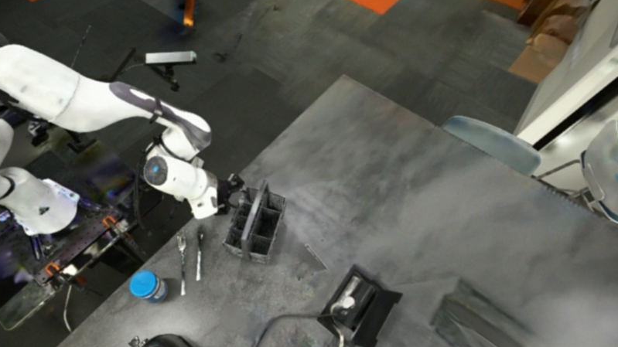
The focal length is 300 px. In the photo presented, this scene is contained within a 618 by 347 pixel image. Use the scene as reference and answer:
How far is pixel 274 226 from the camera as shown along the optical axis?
43.11 inches

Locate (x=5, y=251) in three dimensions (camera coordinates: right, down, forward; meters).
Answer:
(-1.021, 0.263, 0.936)

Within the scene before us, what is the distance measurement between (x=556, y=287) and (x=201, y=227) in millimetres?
1252

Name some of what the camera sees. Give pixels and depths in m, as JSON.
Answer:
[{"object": "black outlet lid", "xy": [371, 320], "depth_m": 0.947}, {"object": "dark grey cutlery basket", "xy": [261, 211], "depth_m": 1.035}]

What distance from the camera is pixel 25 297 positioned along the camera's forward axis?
0.876 metres

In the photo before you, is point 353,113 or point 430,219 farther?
point 353,113

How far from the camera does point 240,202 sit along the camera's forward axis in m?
0.967

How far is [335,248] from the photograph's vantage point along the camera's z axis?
108.4 cm

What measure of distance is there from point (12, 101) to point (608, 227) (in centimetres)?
185.8

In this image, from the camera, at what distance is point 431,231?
3.814 ft

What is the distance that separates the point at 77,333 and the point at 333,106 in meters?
1.286

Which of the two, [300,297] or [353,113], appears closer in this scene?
[300,297]

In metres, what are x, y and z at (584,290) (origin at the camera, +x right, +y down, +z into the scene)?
(0.943, 0.404, 1.111)

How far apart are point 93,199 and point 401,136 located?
4.172 feet

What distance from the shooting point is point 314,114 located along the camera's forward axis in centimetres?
140.8

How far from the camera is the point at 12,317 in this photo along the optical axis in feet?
2.768

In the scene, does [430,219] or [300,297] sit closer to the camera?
[300,297]

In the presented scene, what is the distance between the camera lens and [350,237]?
43.80 inches
